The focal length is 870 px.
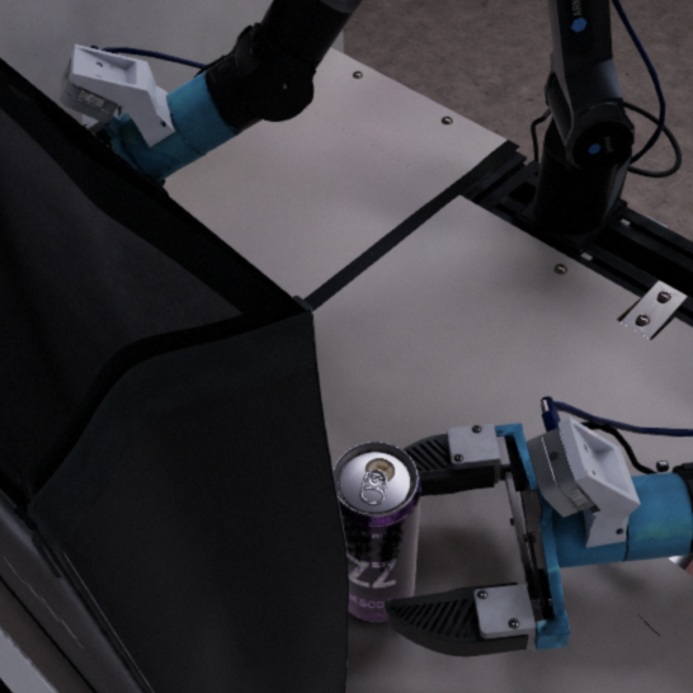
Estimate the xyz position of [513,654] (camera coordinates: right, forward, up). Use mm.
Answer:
(119, 607, -220)

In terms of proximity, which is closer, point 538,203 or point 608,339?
point 608,339

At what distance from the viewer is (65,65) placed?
883mm

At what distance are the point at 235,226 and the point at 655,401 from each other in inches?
17.72

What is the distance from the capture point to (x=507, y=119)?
235.9 centimetres

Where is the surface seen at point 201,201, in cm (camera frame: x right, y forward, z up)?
(-15.3, 94.0, 15.3)

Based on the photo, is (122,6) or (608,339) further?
(122,6)

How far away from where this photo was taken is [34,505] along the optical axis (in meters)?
0.241

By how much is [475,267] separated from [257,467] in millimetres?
567

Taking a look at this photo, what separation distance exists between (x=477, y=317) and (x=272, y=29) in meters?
0.308

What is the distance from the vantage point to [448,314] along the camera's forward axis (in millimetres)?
823

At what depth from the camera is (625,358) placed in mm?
781

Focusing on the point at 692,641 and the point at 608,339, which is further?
the point at 608,339

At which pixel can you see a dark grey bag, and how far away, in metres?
(88, 411), 0.267 metres

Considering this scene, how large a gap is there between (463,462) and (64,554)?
15.32 inches

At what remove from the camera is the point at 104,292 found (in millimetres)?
427

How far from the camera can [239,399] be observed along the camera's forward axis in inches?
11.85

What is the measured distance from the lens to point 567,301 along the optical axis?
829 mm
